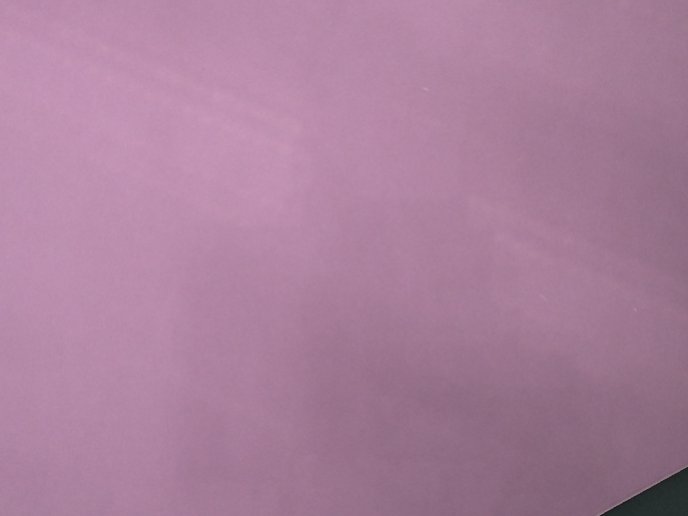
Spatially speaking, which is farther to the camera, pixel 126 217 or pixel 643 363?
pixel 643 363

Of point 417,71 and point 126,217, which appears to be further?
point 417,71

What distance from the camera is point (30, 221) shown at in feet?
0.669

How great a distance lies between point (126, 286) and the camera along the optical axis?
20.5cm

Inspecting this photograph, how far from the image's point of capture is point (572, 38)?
0.907ft

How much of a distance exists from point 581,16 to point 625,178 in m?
0.073

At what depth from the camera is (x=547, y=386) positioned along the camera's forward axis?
0.744ft

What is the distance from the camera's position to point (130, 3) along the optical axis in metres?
0.238

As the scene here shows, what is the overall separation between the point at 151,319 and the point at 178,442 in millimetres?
39

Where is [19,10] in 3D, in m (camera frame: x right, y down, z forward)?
(-0.123, -0.094, 0.227)

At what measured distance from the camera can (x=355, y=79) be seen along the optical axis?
0.816ft

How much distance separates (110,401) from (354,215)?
103 millimetres

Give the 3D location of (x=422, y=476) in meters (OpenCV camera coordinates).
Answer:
(0.023, 0.066, 0.208)

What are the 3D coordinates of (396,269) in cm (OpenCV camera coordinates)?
(1.7, 0.4, 22.8)

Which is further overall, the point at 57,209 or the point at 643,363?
the point at 643,363

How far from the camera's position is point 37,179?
0.209 m

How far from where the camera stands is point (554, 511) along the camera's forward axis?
0.214m

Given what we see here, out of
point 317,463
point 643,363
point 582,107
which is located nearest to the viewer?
point 317,463

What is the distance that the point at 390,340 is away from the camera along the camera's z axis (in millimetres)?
219

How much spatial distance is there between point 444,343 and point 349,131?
8.2 centimetres

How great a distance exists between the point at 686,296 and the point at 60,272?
21.4 cm

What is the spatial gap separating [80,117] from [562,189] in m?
0.177

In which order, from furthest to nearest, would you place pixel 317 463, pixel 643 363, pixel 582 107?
pixel 582 107 > pixel 643 363 > pixel 317 463
